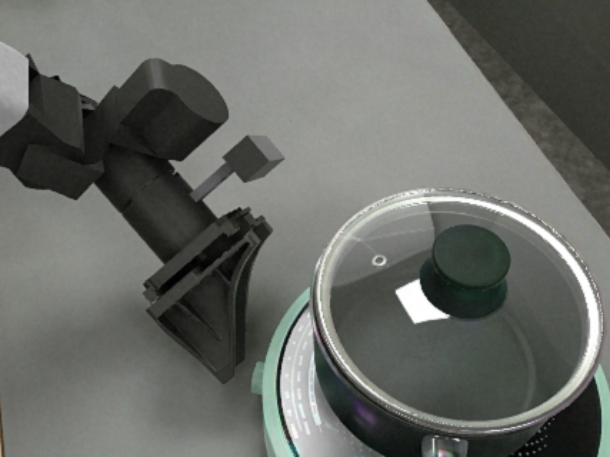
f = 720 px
| the clear glass pot lid at (475, 284) camera depth | 43.6 cm. |
| true distance the clear glass pot lid at (475, 284) to the point at (95, 129) | 30.5 cm. |
| camera-to-point at (493, 6) distance | 210.4 cm. |
| viewer distance to the point at (216, 50) | 91.7 cm. |
| the point at (107, 456) or the point at (552, 46) farther away | The point at (552, 46). |
